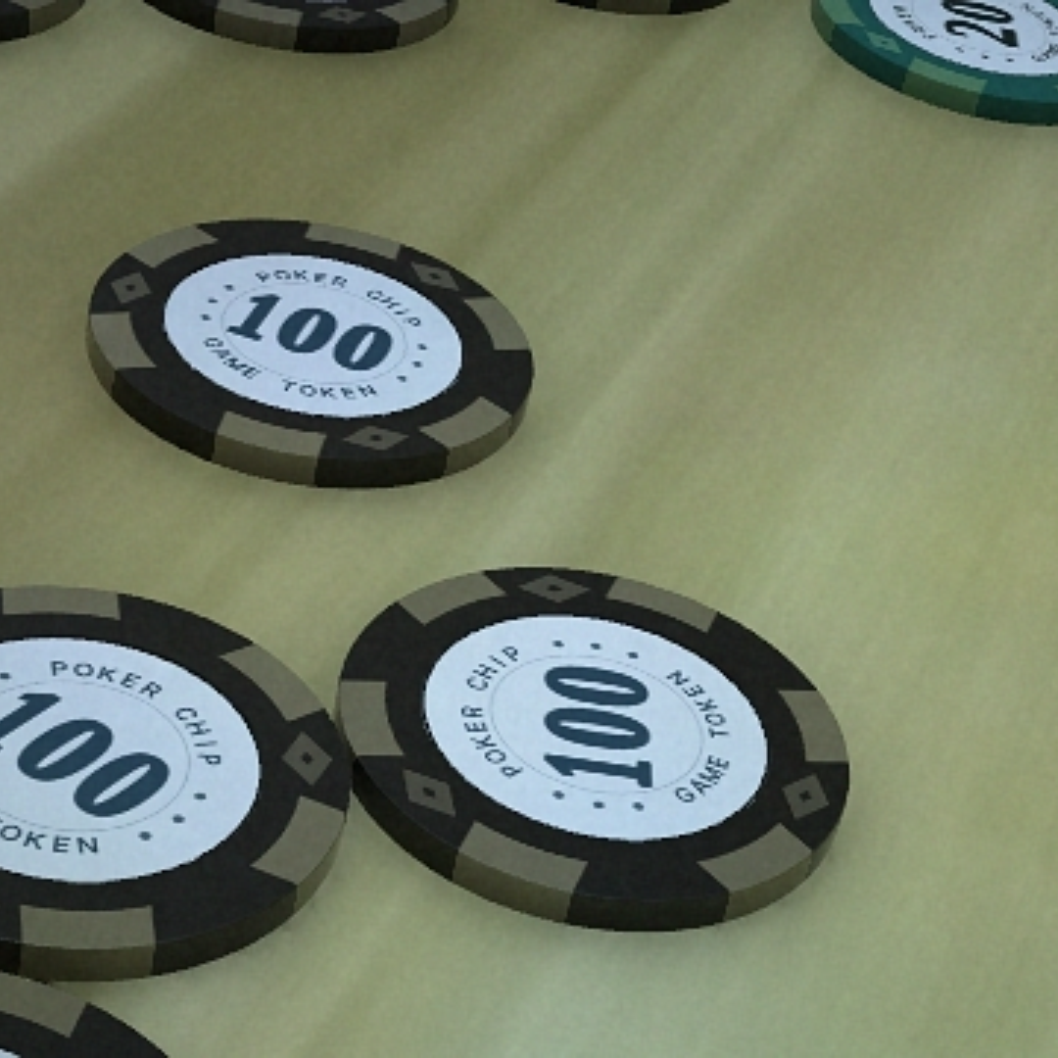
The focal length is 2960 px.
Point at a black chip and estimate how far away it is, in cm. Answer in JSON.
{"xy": [280, 389], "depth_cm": 25.7}
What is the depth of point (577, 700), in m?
0.230
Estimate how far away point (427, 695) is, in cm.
22.6
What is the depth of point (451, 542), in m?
0.249
